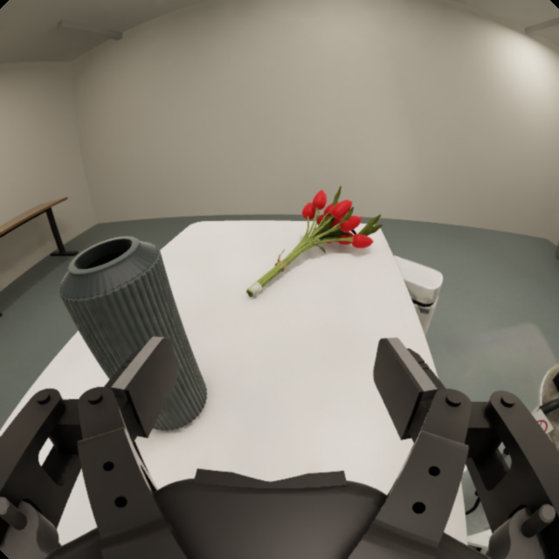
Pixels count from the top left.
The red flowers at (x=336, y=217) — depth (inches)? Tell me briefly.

I'd estimate 21.8 in.

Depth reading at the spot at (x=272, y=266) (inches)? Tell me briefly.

21.8 in from the camera.

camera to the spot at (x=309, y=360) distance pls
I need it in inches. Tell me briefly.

13.3 in, roughly.

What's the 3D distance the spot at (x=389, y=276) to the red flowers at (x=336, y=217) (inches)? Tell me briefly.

The distance is about 6.6 in.

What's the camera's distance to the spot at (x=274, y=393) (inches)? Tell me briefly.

Estimated at 11.6 in.

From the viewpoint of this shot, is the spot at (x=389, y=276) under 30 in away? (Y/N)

Y.

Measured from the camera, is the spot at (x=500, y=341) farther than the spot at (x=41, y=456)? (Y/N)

Y.

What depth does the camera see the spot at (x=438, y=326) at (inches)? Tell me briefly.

About 55.0 in.

